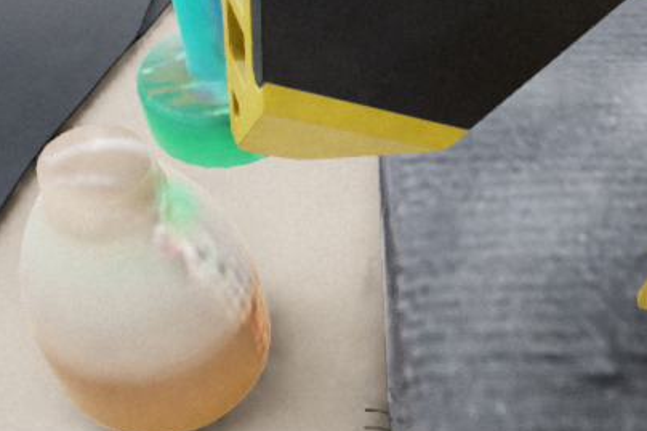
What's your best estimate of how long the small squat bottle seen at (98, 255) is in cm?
~9.0 cm
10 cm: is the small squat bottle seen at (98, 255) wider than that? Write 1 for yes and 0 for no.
0
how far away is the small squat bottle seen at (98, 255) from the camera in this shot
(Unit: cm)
~14.3 cm
